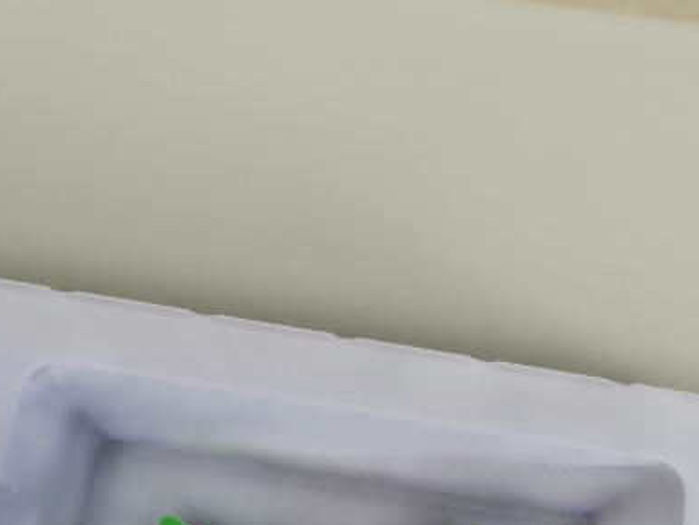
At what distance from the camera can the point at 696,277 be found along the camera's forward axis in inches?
6.74

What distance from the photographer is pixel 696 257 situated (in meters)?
0.173

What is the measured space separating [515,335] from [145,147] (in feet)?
0.250

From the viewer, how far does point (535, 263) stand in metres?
0.171

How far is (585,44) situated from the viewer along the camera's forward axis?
0.187 metres

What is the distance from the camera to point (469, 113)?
0.181m

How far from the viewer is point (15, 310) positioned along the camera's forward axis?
0.134 meters

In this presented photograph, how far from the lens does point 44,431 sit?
0.447ft

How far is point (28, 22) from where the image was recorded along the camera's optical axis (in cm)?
18.4

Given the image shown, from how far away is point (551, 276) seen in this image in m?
0.170

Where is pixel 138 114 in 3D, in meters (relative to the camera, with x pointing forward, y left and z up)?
(0.178, 0.039, 0.027)

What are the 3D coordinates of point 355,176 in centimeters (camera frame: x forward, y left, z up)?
(17.6, -0.1, 1.6)

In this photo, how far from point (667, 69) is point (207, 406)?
0.114m

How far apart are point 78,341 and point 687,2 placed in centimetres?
13.7

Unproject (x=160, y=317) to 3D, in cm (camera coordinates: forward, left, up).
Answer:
(13.4, 2.7, -0.8)

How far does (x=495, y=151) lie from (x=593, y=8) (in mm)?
38
